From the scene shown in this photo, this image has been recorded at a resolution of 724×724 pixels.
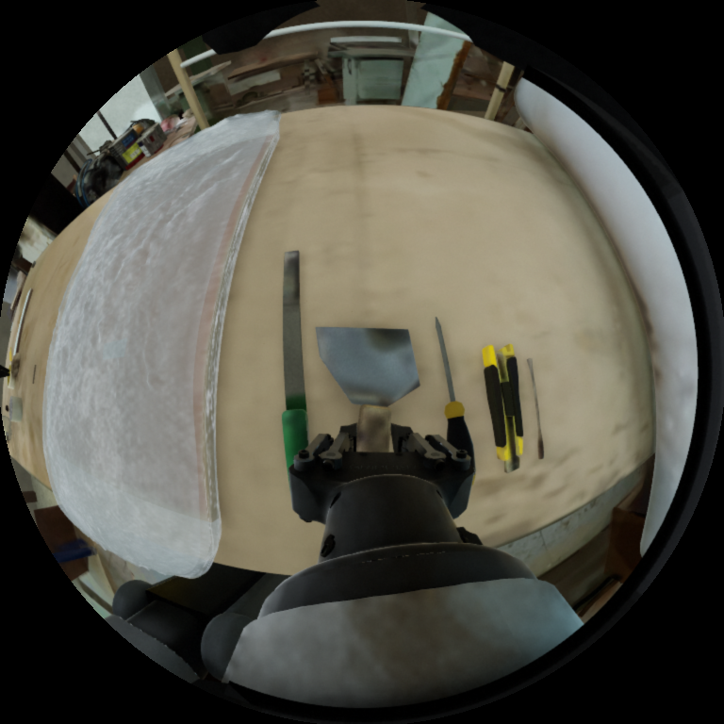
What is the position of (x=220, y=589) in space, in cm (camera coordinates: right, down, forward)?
(-27.1, 43.5, 28.2)

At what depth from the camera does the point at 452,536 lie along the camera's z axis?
0.054 meters

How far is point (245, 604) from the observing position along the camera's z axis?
0.265m

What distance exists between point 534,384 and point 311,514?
27.5 cm

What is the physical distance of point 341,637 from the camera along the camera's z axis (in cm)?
1.7

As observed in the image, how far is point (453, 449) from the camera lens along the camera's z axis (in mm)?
122

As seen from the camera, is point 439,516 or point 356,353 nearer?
point 439,516

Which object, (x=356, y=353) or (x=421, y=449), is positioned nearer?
(x=421, y=449)

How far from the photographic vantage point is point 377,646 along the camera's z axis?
0.015m

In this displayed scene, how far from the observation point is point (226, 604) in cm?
24.3

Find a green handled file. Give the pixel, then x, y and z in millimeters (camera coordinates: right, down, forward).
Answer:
[296,386], at (-67, 25, 249)

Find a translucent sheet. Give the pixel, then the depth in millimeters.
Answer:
(100, 415), 207 millimeters

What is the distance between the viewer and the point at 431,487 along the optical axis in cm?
8.3

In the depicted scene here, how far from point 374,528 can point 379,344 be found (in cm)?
20.0

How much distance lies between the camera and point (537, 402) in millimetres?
244

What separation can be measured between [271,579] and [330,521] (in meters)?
0.579

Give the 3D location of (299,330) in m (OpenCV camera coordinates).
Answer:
(-0.067, -0.034, 0.261)

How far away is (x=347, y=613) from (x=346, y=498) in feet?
0.192

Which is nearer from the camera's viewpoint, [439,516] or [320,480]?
[439,516]
